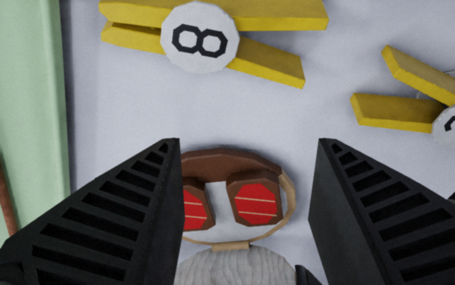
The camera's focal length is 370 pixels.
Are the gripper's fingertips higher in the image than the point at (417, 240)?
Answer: Yes.
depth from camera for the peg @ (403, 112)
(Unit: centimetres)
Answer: 15.6
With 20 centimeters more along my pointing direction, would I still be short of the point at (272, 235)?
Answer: No.
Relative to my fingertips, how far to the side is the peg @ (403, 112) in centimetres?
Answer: 6.8 to the right
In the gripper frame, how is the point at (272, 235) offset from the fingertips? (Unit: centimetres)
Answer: 2.5 to the right, 11.5 down, 10.3 forward
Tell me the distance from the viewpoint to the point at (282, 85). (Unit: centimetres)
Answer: 16.3
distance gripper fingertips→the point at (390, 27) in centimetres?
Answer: 8.8
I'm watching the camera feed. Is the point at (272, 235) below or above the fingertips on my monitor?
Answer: Below.
